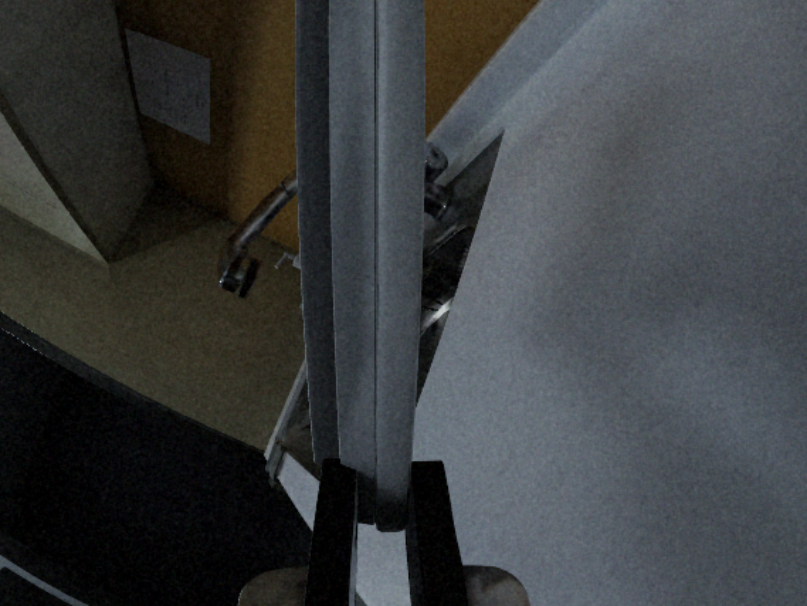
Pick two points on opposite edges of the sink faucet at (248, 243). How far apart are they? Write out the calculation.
Real size ≈ 16.0 cm
Opposite edges: (227, 291), (274, 188)
Apparent size = √((274 − 227)² + (291 − 188)²) = 113 px
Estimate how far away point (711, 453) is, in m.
0.110
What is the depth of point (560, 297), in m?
0.243
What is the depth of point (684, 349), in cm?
14.1
